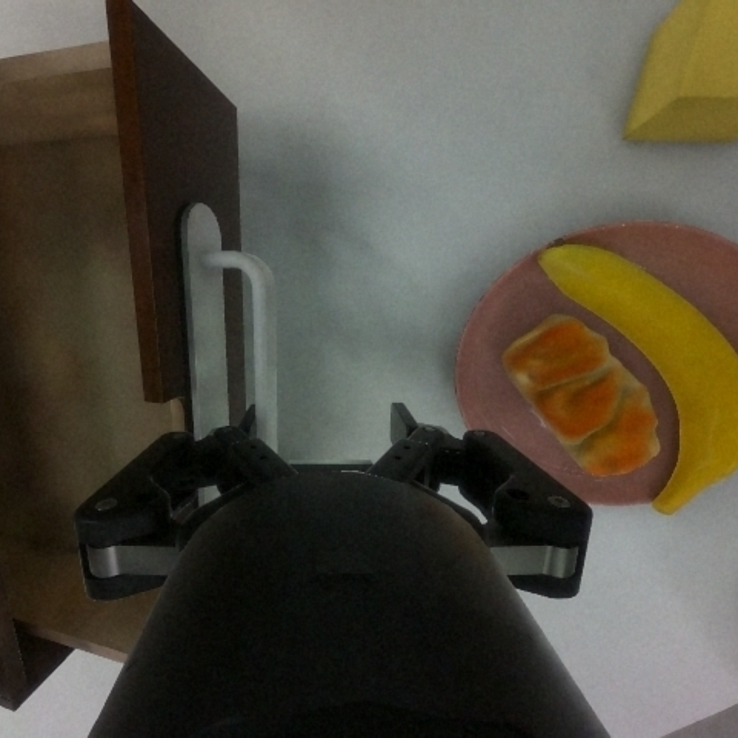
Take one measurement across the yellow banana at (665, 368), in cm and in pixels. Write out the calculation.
True size ≈ 16.0 cm
Opposite edges: (612, 252), (718, 481)
Size in the image = √((718 - 612)² + (481 - 252)²) = 252 px
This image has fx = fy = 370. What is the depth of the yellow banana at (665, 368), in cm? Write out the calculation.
Depth = focal length · true size / size in the image = 370 · 16.0 / 252 = 23.5 cm
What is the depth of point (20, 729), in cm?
63.2
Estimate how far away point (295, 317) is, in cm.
33.4
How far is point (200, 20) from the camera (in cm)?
30.1
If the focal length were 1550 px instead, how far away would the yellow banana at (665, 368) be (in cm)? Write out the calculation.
Depth = focal length · true size / size in the image = 1550 · 16.0 / 252 = 98.4 cm
